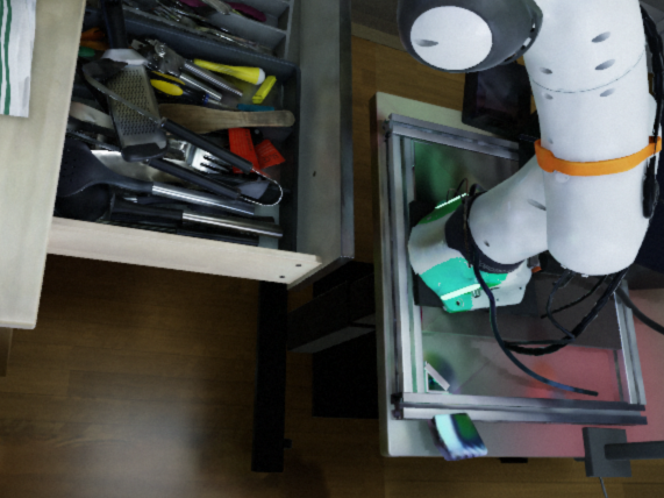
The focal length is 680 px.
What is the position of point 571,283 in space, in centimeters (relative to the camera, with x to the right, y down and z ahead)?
(42.4, 6.1, 120.1)

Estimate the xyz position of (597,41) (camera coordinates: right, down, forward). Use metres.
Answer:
(0.234, -0.184, 0.597)

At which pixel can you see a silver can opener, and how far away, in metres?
(162,56), 1.008 metres

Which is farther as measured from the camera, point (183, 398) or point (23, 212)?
point (183, 398)

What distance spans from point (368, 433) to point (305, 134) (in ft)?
3.273

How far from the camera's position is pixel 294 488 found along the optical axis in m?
1.679

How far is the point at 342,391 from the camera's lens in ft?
5.403

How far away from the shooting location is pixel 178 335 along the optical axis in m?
1.666

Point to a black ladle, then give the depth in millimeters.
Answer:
(81, 206), 897 millimeters

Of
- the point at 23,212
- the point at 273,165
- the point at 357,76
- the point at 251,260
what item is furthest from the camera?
the point at 357,76

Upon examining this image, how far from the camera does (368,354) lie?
67.20 inches

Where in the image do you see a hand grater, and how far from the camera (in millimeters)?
(134,84), 955 millimeters

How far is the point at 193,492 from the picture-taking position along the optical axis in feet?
5.160

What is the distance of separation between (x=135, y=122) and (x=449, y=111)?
0.597m

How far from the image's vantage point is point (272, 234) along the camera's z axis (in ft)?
3.316

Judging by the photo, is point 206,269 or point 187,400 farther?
point 187,400

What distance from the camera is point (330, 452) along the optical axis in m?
1.747

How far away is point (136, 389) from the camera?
5.203 ft

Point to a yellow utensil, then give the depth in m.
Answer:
(259, 76), 1.076 m

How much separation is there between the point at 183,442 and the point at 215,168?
85.3cm

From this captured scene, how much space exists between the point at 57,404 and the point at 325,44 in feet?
3.281
